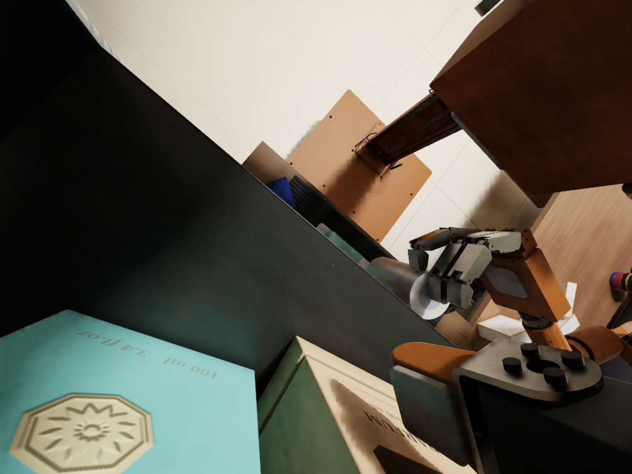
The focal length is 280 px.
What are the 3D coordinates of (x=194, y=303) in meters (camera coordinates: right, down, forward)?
(-0.065, 0.036, 0.150)

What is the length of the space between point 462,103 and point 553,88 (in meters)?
0.129

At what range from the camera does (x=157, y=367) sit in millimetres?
120

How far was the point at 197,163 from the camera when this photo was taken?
149 mm

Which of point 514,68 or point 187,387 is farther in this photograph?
point 514,68

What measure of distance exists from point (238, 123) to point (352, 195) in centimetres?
72.4

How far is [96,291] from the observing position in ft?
0.456

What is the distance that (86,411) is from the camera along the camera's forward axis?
8.4 centimetres

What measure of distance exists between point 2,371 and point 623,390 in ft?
0.524

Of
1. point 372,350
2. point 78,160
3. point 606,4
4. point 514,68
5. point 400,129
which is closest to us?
point 78,160

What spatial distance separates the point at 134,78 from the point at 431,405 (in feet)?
0.622

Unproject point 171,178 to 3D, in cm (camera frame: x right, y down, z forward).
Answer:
(-7.5, -3.1, 14.6)

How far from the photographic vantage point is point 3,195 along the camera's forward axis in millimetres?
129

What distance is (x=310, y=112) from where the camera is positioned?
5.156ft

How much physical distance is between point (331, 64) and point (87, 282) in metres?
1.782

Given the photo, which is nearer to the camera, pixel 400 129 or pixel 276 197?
pixel 276 197

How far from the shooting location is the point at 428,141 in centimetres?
98.2

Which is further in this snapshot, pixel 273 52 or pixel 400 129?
pixel 273 52

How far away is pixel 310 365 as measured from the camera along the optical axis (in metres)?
0.127

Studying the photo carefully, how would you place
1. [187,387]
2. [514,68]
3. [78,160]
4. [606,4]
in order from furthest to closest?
[514,68] → [606,4] → [78,160] → [187,387]

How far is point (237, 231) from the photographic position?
0.155m

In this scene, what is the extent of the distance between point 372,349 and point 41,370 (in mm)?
153

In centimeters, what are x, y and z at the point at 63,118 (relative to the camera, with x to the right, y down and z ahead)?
(-12.1, -5.7, 13.5)
